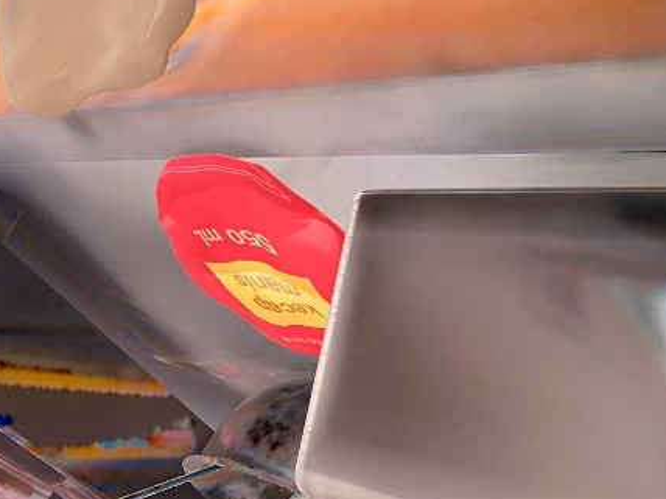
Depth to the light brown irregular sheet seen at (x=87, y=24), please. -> 35.7 centimetres
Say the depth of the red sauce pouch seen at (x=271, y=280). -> 37.7 centimetres
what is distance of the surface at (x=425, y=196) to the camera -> 25.3 centimetres
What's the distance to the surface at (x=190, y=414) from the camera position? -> 59.6 centimetres
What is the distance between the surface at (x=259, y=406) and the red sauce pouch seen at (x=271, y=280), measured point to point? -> 13.8 centimetres
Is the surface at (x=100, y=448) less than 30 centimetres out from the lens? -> no
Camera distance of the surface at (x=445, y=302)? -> 23.8 centimetres
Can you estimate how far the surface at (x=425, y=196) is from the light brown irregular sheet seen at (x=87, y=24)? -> 18.6 centimetres
